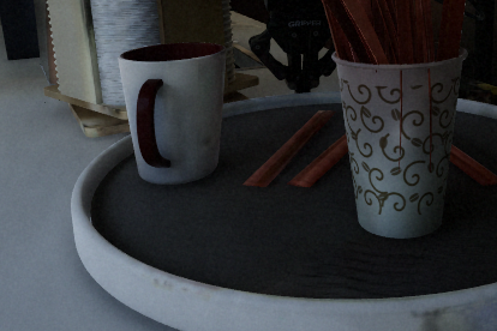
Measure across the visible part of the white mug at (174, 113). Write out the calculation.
Physical span ≈ 7.8 cm
Edges: (128, 120), (223, 106)
Span in the image = √((223 - 128)² + (120 - 106)²) = 96 px
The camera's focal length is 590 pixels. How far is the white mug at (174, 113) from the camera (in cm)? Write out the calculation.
Distance from the camera = focal length × physical span / span in the image = 590 × 7.8 / 96 = 47.9 cm
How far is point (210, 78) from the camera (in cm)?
48.8
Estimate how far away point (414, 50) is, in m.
0.412
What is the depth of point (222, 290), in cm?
32.0
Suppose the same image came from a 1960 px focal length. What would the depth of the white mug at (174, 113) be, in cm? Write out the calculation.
Distance from the camera = focal length × physical span / span in the image = 1960 × 7.8 / 96 = 159.2 cm
